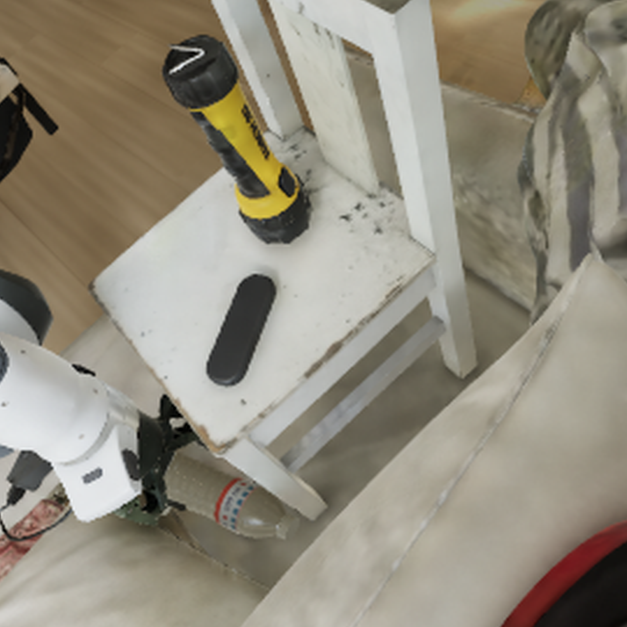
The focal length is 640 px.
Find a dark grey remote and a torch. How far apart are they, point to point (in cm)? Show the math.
Dark grey remote: pixel (249, 293), depth ≈ 59.8 cm
Torch: pixel (284, 198), depth ≈ 58.1 cm
Difference in the image plane ≈ 9.2 cm
Depth difference = 59.8 - 58.1 = 1.7 cm
Straight-line distance = √(difference in the image plane² + depth difference²) = √(9.2² + 1.7²) = 9.4 cm
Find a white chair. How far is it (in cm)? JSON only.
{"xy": [326, 330], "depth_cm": 56.9}
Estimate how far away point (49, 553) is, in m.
0.684
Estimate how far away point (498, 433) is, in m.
0.387
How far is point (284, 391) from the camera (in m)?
0.554
